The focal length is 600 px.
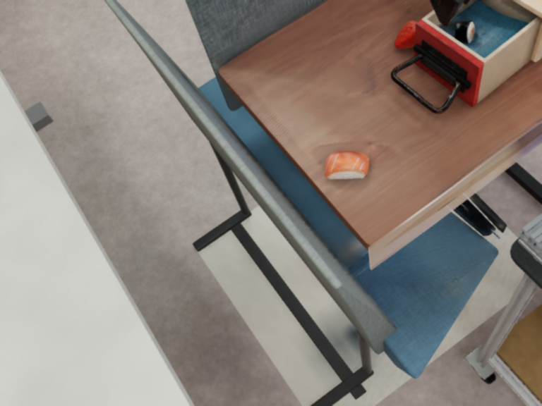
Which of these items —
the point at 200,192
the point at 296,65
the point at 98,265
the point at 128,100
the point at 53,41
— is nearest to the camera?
the point at 98,265

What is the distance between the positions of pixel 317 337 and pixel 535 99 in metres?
0.80

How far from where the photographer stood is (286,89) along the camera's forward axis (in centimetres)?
94.5

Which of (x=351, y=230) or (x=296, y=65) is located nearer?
(x=351, y=230)

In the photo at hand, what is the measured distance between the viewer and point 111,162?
5.932 feet

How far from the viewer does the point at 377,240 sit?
0.80 m

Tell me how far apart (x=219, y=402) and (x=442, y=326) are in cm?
68.8

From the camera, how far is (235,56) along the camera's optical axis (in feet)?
3.25

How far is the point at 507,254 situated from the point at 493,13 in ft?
2.47

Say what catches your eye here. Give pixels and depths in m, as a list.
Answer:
- black drawer handle (440,50): 0.841 m

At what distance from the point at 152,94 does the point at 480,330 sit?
1.20m

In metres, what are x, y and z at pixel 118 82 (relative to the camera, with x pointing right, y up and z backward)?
(-0.502, 0.397, -1.955)

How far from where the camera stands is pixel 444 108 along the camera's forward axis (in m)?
0.83

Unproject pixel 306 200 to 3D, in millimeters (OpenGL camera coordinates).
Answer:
(64, 4, -1074)

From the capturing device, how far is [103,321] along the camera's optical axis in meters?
0.77

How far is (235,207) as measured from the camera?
1.66m

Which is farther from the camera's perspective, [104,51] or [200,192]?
[104,51]

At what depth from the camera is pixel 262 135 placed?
115.6 centimetres
